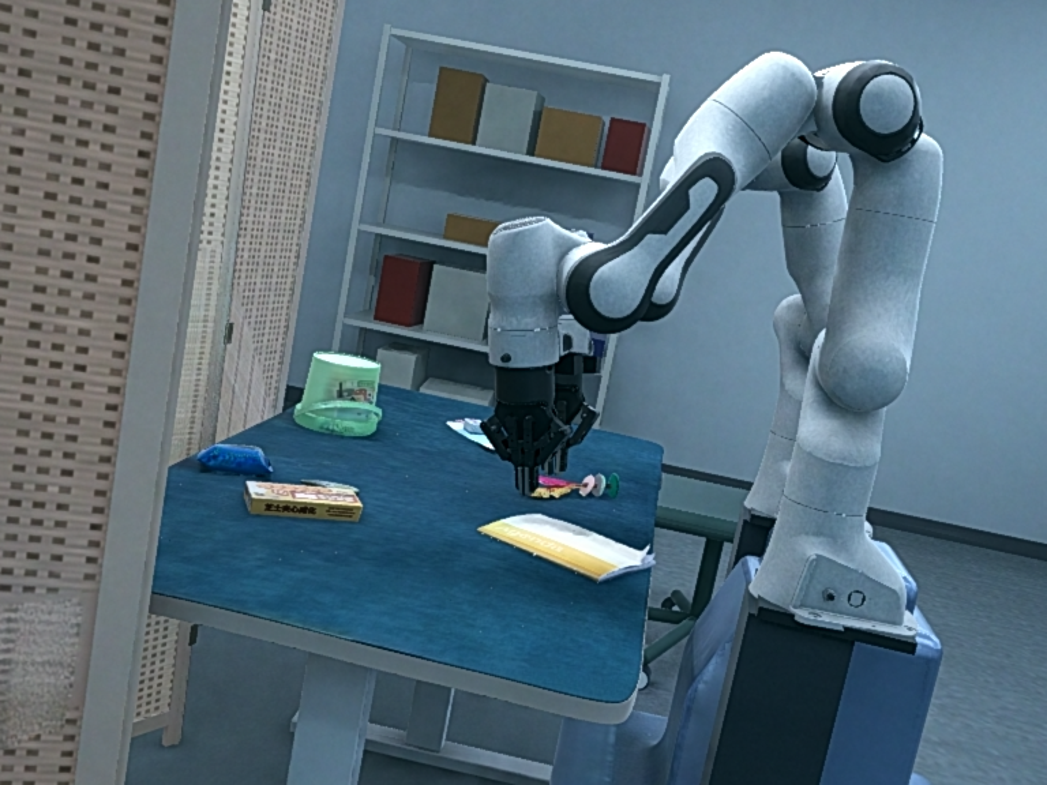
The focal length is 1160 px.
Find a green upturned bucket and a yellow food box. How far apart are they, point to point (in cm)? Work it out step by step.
Green upturned bucket: pixel (341, 408), depth ≈ 205.3 cm
Yellow food box: pixel (331, 503), depth ≈ 157.2 cm
Difference across the image ≈ 13.7 cm
Depth difference = 205.3 - 157.2 = 48.1 cm
Straight-line distance = √(difference across the image² + depth difference²) = √(13.7² + 48.1²) = 50.0 cm
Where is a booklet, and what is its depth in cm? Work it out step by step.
Position in the image: (547, 540)
Opposite edges: (489, 523), (640, 569)
Apparent size = √((640 - 489)² + (569 - 523)²) = 158 px
Physical size ≈ 22.5 cm
Distance = focal length × physical size / apparent size = 1160 × 22.5 / 158 = 165.2 cm
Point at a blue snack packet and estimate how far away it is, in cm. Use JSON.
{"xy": [214, 454], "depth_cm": 168.3}
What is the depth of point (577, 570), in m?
1.546
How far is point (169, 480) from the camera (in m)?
1.613
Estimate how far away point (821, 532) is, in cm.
151.2
